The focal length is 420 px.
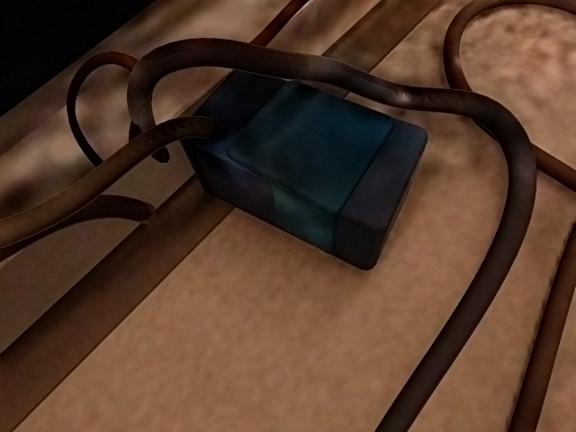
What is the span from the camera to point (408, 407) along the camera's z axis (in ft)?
0.812

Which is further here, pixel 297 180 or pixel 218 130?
pixel 218 130

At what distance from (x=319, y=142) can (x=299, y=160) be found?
18 millimetres

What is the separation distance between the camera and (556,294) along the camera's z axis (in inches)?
10.65

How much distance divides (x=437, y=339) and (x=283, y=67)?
0.192 m

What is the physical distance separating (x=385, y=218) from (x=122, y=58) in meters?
0.166

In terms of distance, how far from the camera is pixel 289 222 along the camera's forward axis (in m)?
0.294

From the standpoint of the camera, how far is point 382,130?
10.33 inches

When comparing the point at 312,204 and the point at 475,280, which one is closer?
the point at 312,204

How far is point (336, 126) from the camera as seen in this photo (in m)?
0.267

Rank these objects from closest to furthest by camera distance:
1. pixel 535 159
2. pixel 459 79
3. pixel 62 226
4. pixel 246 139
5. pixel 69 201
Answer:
pixel 69 201, pixel 62 226, pixel 246 139, pixel 535 159, pixel 459 79

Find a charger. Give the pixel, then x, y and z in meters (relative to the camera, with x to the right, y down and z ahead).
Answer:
(269,138), at (-0.012, -0.049, 0.266)

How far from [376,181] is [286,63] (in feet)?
0.279

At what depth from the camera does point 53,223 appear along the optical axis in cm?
21.4

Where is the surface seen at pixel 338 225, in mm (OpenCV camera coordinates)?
(31, 6, 256)

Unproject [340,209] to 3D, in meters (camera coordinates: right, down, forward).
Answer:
(0.030, -0.004, 0.242)

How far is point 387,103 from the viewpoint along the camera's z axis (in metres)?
0.329

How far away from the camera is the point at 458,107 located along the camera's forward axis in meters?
0.328
